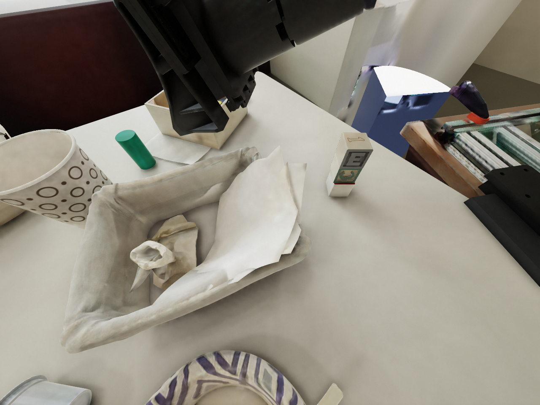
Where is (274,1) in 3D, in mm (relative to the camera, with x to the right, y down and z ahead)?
(3, -128, 116)

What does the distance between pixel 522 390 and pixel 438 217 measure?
0.178 m

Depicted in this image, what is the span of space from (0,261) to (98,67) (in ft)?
2.631

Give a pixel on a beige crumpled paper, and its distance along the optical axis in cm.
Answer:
[171, 228], 21.7 cm

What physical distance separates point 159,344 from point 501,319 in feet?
1.189

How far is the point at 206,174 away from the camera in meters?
0.218

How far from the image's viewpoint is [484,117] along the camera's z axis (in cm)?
33.0

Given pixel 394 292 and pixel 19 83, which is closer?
pixel 394 292

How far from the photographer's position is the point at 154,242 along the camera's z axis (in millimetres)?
172

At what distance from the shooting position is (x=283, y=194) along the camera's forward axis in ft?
0.545

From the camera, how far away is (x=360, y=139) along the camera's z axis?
0.217m

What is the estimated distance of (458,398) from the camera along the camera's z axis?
6.42 inches

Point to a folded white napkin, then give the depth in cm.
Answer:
(260,201), 17.9 cm

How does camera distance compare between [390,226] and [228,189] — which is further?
[390,226]

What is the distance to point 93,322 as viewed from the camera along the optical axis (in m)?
0.122

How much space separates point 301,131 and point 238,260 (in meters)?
0.314

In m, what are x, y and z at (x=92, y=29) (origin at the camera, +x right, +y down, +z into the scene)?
(-0.615, -0.599, 0.629)

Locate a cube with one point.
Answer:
[344,176]

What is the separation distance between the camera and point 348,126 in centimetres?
37.9

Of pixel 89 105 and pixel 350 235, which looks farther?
pixel 89 105
